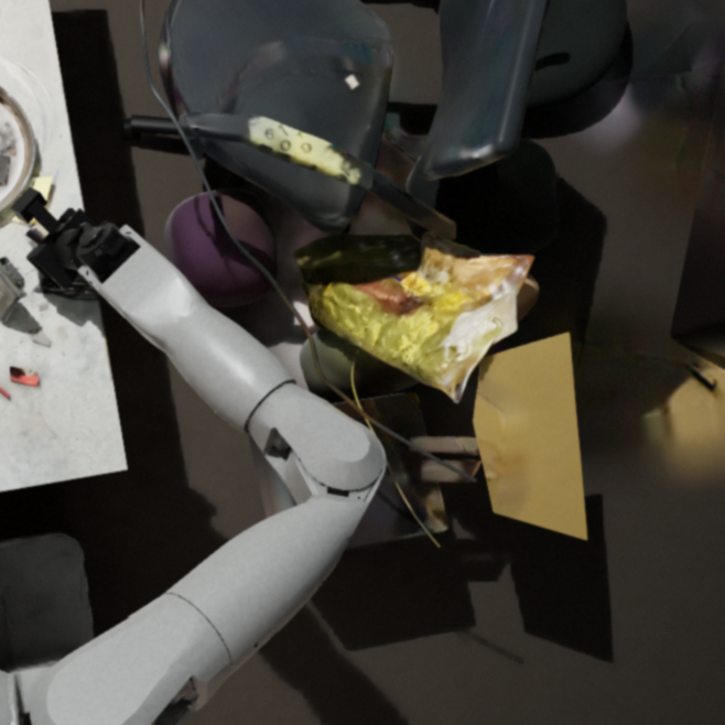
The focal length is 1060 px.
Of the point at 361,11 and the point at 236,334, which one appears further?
the point at 361,11

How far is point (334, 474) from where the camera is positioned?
4.147 ft

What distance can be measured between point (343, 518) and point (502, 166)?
1.204 metres

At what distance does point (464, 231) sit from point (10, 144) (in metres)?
0.993

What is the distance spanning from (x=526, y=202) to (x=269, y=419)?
45.15 inches

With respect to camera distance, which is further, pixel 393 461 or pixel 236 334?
pixel 393 461

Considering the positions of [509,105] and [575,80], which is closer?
[509,105]

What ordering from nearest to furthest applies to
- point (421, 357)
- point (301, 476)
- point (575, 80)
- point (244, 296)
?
point (301, 476)
point (421, 357)
point (244, 296)
point (575, 80)

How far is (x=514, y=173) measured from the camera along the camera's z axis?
2244 millimetres

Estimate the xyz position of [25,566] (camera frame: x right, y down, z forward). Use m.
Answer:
(-0.639, 0.388, 1.992)

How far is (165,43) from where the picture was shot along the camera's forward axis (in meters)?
2.001

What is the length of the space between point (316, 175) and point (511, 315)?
0.467 m

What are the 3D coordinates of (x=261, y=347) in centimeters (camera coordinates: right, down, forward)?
(-12.9, -1.9, 135.4)

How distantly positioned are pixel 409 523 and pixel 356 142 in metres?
0.748

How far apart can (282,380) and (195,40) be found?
0.956 meters

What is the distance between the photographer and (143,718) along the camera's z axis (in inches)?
40.10

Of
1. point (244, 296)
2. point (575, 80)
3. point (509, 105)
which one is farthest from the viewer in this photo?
point (575, 80)

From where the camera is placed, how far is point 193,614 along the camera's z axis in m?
1.097

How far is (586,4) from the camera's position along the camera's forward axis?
2588 mm

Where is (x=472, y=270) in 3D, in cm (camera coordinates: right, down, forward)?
(20.5, -17.2, 200.1)

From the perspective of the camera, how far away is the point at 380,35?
209.5 cm

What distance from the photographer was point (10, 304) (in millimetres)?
1529

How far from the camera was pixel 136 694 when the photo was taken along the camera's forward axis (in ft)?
3.368
